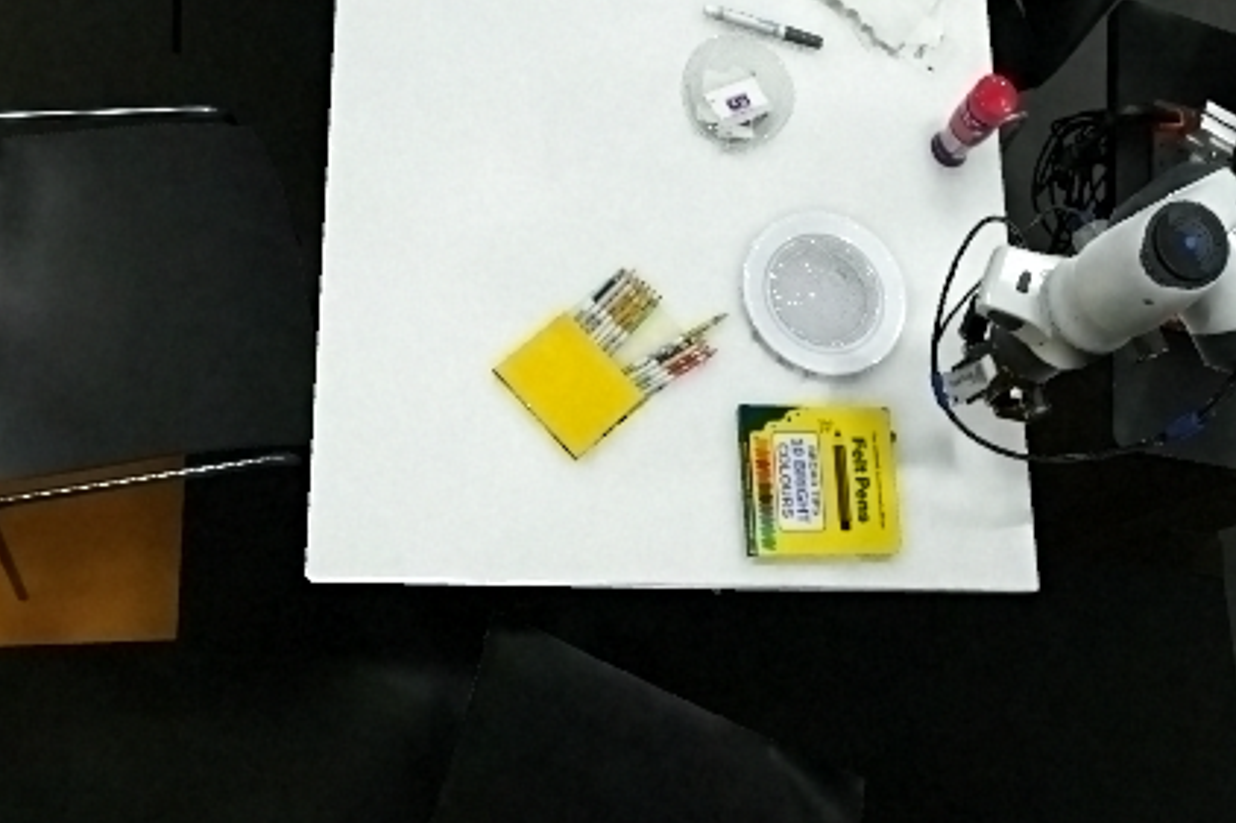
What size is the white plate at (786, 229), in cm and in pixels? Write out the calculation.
Real size ≈ 19.1 cm
Edge pixels: (786, 216), (864, 371)
Size in pixels = sqrt((864 - 786)^2 + (371 - 216)^2) = 174 px
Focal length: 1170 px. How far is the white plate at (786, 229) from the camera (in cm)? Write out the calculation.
Distance = focal length * real size / size in pixels = 1170 * 19.1 / 174 = 128.4 cm
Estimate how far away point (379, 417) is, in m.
1.122
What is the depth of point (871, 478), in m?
1.233
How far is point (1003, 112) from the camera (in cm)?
125.6
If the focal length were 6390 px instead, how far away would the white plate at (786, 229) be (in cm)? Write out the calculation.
Distance = focal length * real size / size in pixels = 6390 * 19.1 / 174 = 701.4 cm
